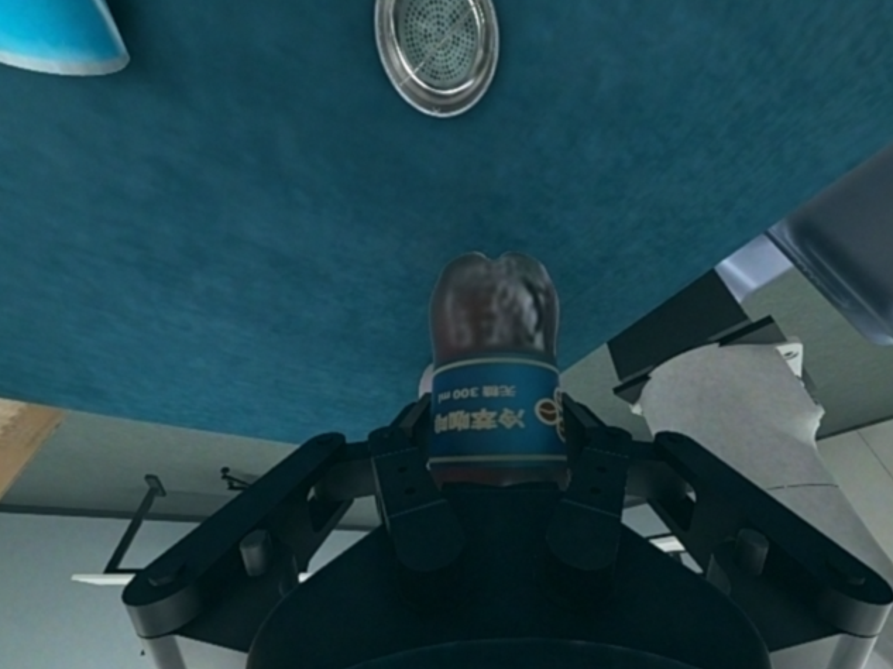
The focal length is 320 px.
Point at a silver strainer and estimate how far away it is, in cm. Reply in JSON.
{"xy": [415, 10], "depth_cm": 13.9}
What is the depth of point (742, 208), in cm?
21.9
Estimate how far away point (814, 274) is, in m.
0.389
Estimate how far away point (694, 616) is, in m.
0.053
